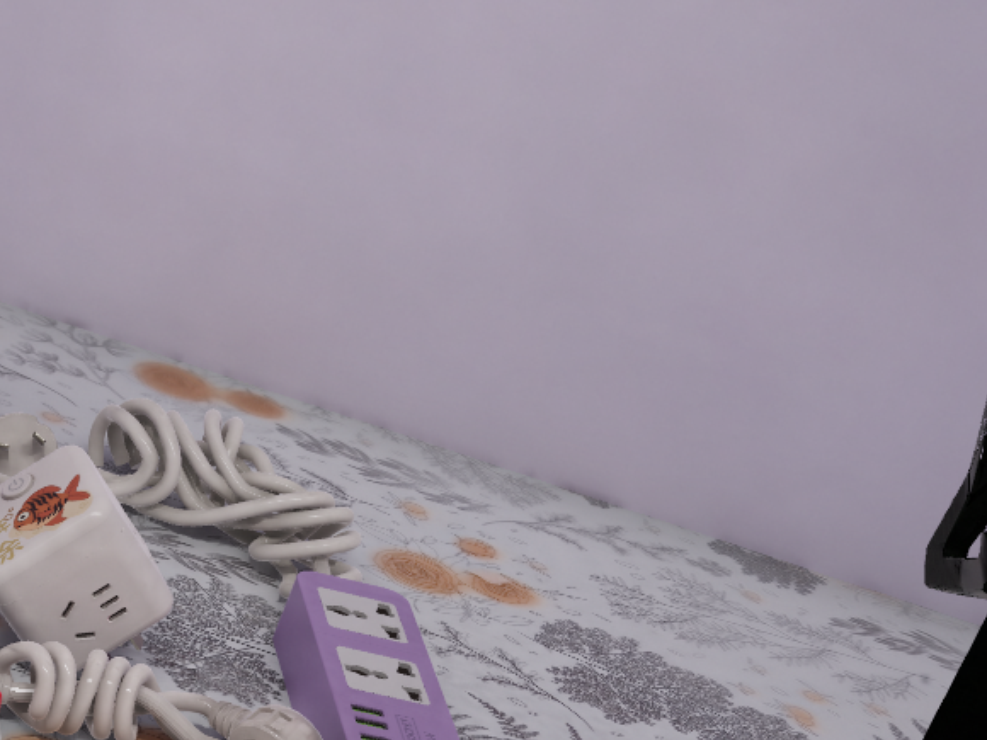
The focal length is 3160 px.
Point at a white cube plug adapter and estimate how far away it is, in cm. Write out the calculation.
Position in the image: (50, 569)
Opposite edges: (8, 479), (117, 646)
Size in pixels = sqrt((117 - 8)^2 + (646 - 479)^2) = 199 px
Real size ≈ 7.6 cm
Depth = focal length * real size / size in pixels = 3160 * 7.6 / 199 = 120.7 cm
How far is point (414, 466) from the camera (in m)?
1.500
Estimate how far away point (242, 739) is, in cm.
115.2
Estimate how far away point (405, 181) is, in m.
1.484
